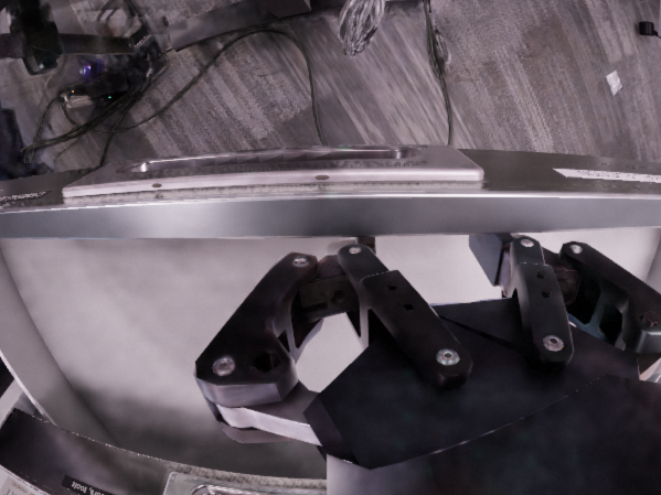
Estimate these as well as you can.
Give the up/down error between the gripper's forward axis and the point at 315,465, measured in the wrist camera view. Roughly is fine.
Answer: Down 31 centimeters.
For alignment with the point at 34,186, how should the TCP move sideways and vertically in the tool frame? Roughly is fine.
Answer: Left 24 centimeters / up 3 centimeters.
How far forward of the tool tip is the point at 315,465, along the tool axis? Roughly is fine.
Answer: 4 centimeters.
How far do I shift left or right to line up with the point at 315,465? Roughly is fine.
Answer: Left 8 centimeters.
